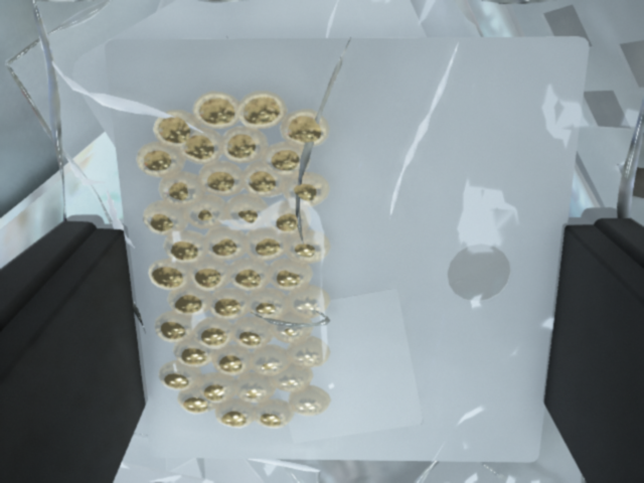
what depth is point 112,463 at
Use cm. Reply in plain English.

6.7cm from the camera.

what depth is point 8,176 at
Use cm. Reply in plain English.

11.9cm from the camera.

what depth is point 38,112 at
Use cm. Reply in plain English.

8.9cm from the camera.

